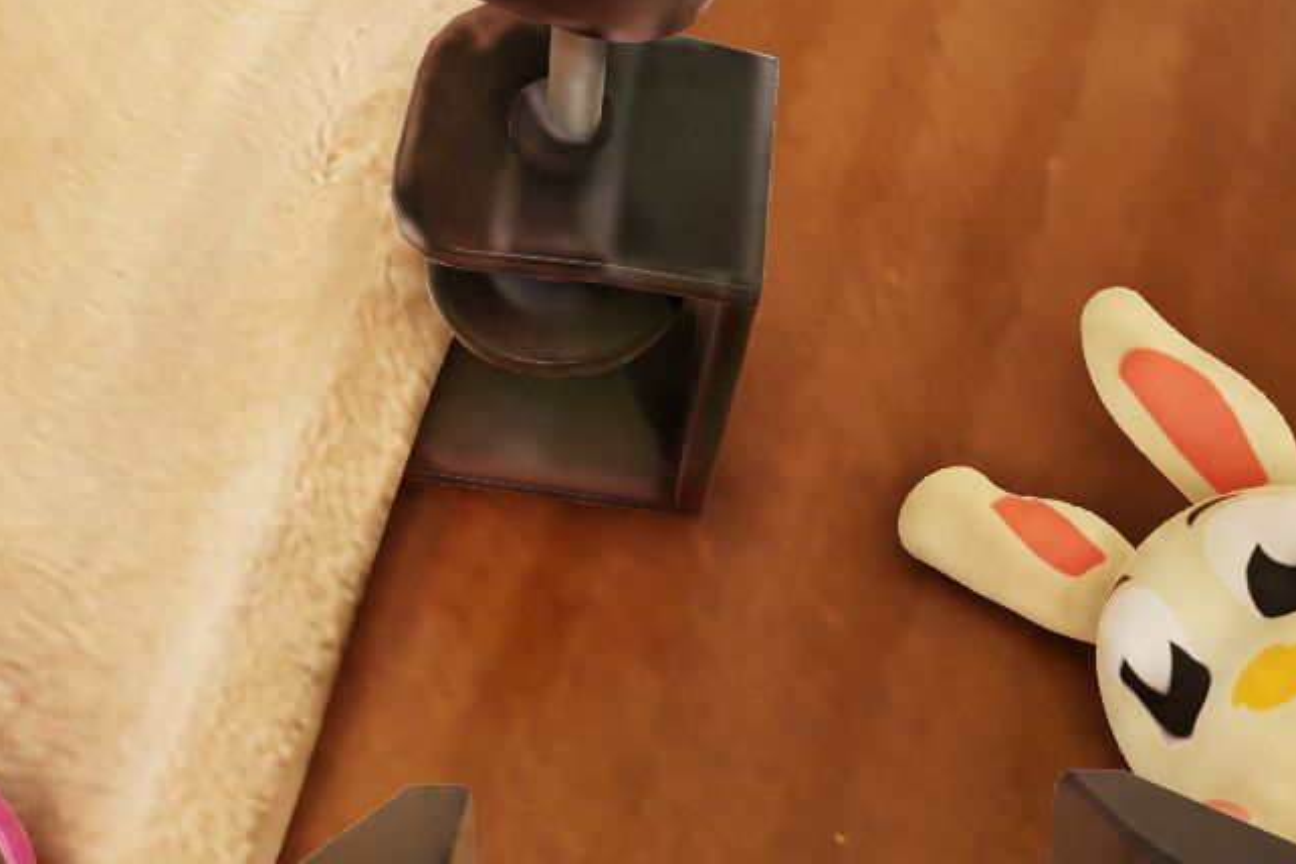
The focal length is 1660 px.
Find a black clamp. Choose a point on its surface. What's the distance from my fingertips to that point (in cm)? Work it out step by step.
Where the fingertips would meet: pixel (760, 858), depth ≈ 10.8 cm
Black clamp: pixel (570, 148), depth ≈ 24.2 cm
Forward = object depth - fingertip depth = 24.2 - 10.8 = 13.4 cm
Right of the fingertips ≈ -1.0 cm
Down from the fingertips ≈ -6.9 cm
Total distance = √(forward² + right² + down²) = √(13.4² + (-1.0)² + (-6.9)²) = 15.1 cm
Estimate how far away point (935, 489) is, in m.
0.28
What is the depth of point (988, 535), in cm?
28.1
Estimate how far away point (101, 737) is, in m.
0.24
